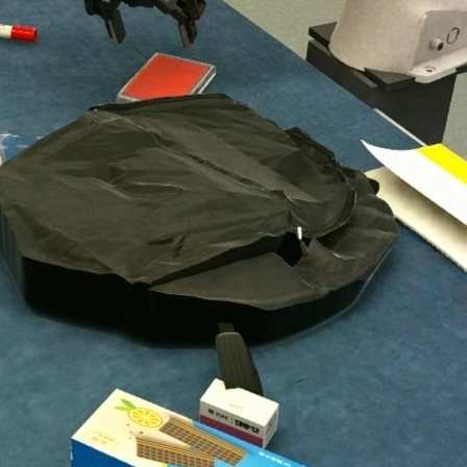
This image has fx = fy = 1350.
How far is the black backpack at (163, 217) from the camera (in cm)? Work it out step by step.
Actual size ≈ 37.4 cm
Endpoints: (10, 158), (361, 294)
Size in pixels = √((361 - 10)² + (294 - 158)²) = 376 px
Distance from the camera = focal length × actual size / size in pixels = 1350 × 37.4 / 376 = 134.3 cm
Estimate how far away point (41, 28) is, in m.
1.766
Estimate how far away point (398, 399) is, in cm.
120.3
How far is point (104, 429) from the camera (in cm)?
101.5
